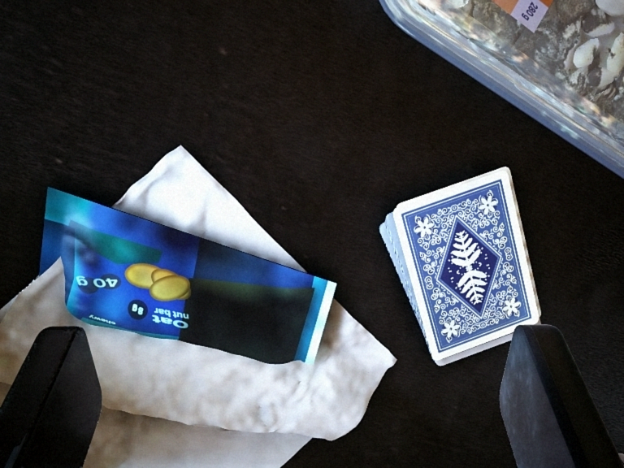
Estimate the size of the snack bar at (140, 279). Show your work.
True span ≈ 14.3 cm
Edge pixels: (42, 246), (319, 339)
Apparent span = √((319 − 42)² + (339 − 246)²) = 292 px
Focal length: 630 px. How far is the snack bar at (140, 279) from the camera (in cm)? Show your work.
Depth = focal length × true span / apparent span = 630 × 14.3 / 292 = 30.9 cm
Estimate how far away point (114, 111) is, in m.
0.294
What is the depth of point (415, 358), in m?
0.353
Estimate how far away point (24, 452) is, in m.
0.088
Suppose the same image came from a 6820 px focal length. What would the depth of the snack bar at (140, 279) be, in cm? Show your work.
Depth = focal length × true span / apparent span = 6820 × 14.3 / 292 = 334.0 cm
